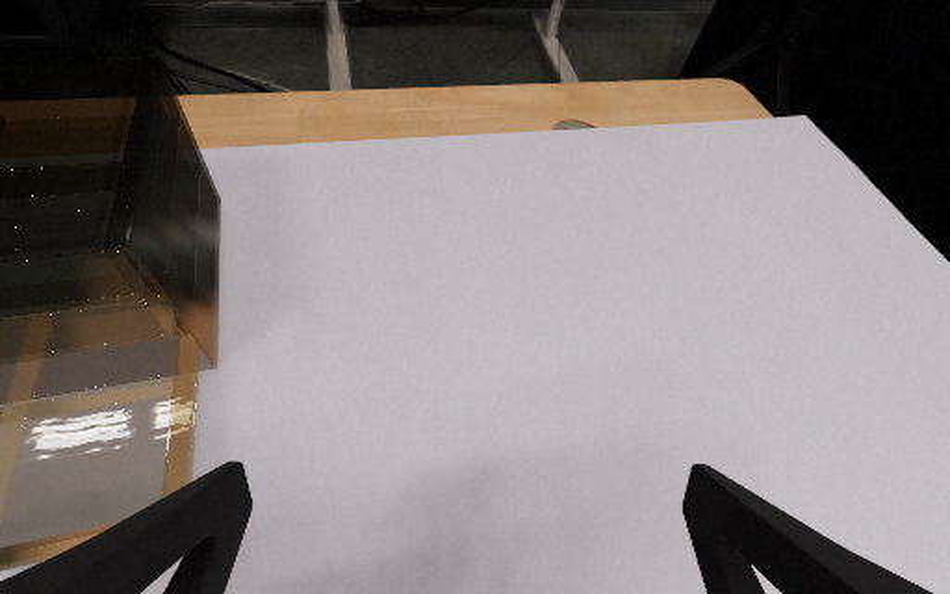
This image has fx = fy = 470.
Depth to the spot at column 349, row 180, please. (in cm)
35.2 cm
fingertips—the spot at column 397, row 487 distance in cm?
14.5 cm
distance left right from fingers to the spot at column 865, row 253 in cm?
32.0 cm right
Which way should I jog the tool to line it up with the spot at column 349, row 180, left or right?
left
Self-check: in my camera frame, up or down to aim at the spot at column 349, row 180?
up
how far forward must the claw go to be level with the spot at column 865, row 253
(in cm)
28.7 cm
